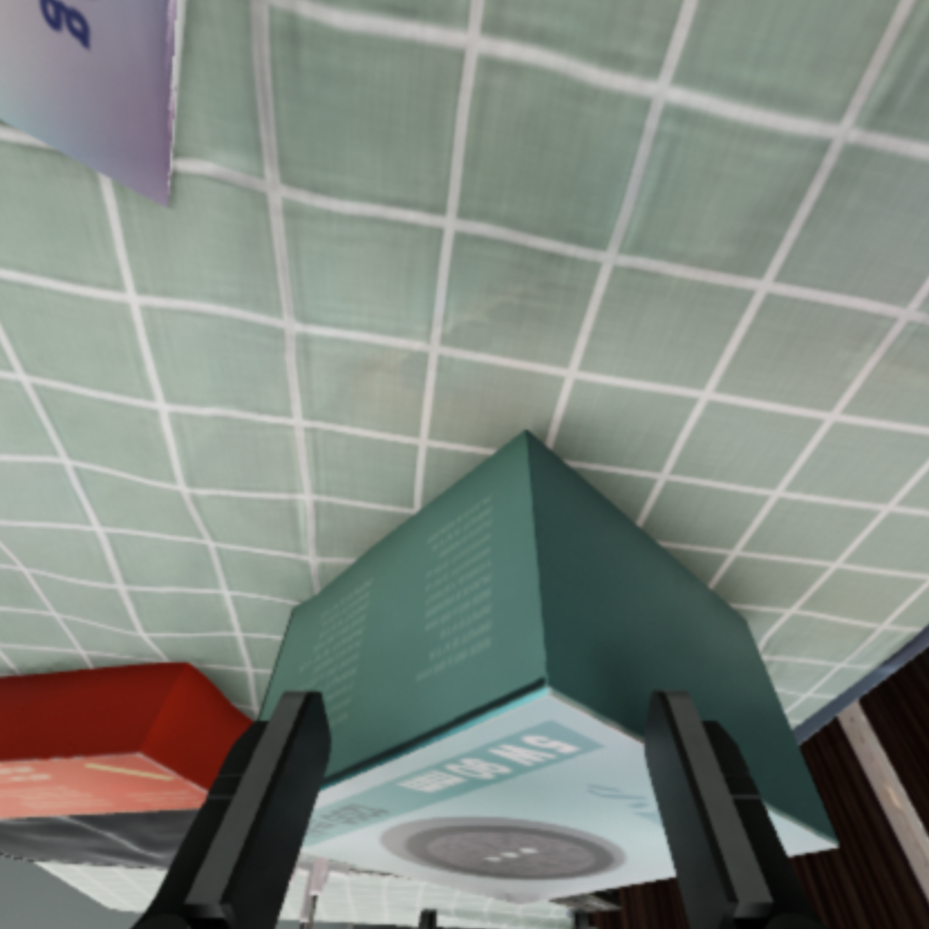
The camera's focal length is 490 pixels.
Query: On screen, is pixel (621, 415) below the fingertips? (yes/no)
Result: No.
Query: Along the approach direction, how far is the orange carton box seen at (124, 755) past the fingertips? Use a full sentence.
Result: For the fingertips to be even with the orange carton box seen at (124, 755), the arm must advance 8.7cm.
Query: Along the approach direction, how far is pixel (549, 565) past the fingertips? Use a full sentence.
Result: For the fingertips to be even with pixel (549, 565), the arm must advance 3.9cm.
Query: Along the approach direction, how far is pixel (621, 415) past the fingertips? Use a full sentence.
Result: For the fingertips to be even with pixel (621, 415), the arm must advance 9.0cm.
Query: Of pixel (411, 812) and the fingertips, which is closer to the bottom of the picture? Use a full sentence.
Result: Pixel (411, 812) is closer to the bottom edge than the fingertips.
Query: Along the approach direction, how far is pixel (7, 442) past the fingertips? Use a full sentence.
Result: For the fingertips to be even with pixel (7, 442), the arm must advance 9.6cm.
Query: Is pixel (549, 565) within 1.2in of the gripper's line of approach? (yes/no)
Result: Yes
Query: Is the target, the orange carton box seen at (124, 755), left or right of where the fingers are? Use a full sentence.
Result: Measured against the claw, the orange carton box seen at (124, 755) lies left.
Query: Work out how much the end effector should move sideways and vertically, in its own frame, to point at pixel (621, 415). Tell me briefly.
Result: Shift 4.6cm to the right and 3.5cm up.
